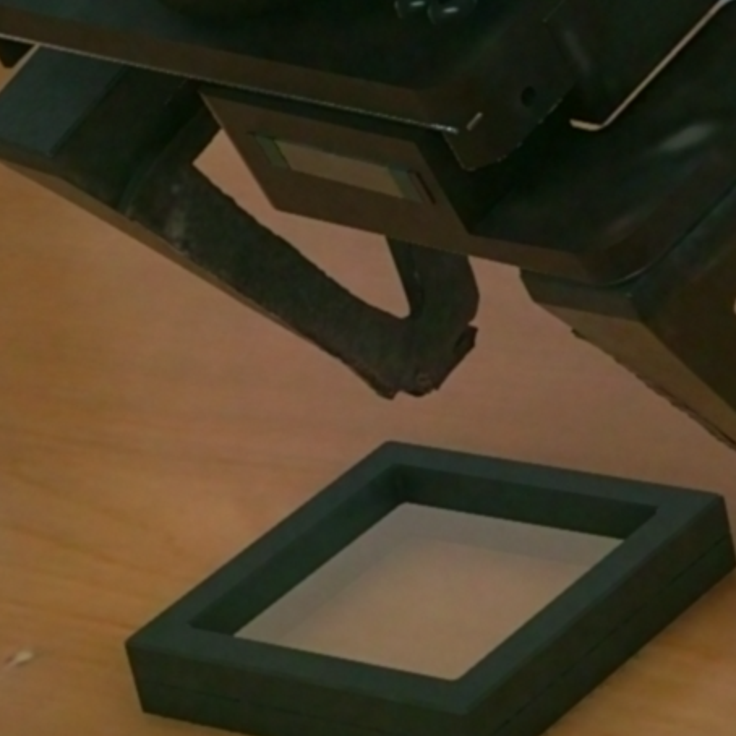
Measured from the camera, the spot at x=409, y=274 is 672 mm away.
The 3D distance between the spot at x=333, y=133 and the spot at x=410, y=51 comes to 18 mm.
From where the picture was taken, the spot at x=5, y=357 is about 882 mm away.
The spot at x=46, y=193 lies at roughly 952 mm from the camera.
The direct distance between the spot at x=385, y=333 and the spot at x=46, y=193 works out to 293 mm.
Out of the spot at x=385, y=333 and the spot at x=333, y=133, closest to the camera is the spot at x=333, y=133.
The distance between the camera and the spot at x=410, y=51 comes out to 553 mm.
